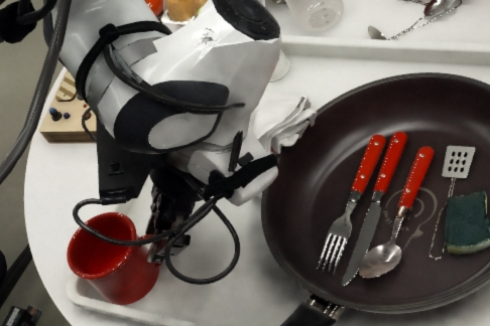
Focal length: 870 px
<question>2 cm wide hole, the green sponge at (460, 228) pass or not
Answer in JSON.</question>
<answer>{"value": false}</answer>
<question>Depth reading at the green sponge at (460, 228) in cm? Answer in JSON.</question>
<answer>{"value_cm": 92.2}</answer>
